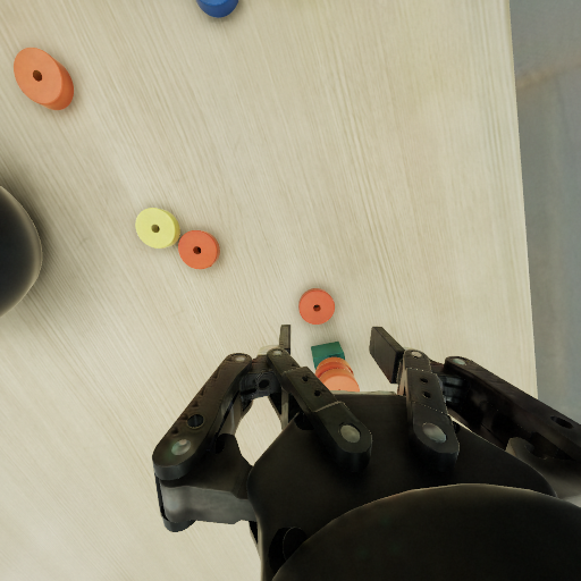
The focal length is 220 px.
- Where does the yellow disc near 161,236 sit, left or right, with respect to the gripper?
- In this image, the yellow disc near 161,236 sits on the gripper's left.
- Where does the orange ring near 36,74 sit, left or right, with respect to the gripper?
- In this image, the orange ring near 36,74 sits on the gripper's left.
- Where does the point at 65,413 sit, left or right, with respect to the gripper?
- In this image, the point at 65,413 sits on the gripper's left.
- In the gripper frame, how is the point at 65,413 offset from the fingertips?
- In the end effector's own frame, reaching the point at 65,413 takes a move of 29.6 centimeters to the left, 13.5 centimeters down and 6.8 centimeters forward.
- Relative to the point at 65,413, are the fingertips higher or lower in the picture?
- In the picture, the fingertips appear higher than the point at 65,413.
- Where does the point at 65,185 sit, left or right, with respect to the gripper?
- In this image, the point at 65,185 sits on the gripper's left.
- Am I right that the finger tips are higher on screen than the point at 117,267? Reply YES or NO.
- NO.
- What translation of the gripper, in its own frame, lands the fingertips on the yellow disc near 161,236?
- Measured from the fingertips in the end effector's frame, the yellow disc near 161,236 lies 14.6 centimeters to the left, 7.0 centimeters up and 5.8 centimeters forward.
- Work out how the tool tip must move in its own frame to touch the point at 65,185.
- The fingertips will meet the point at 65,185 after a gripper-frame move of 23.3 centimeters to the left, 11.5 centimeters up and 7.0 centimeters forward.
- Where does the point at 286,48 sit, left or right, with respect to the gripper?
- In this image, the point at 286,48 sits on the gripper's left.
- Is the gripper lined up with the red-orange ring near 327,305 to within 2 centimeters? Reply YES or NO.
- YES
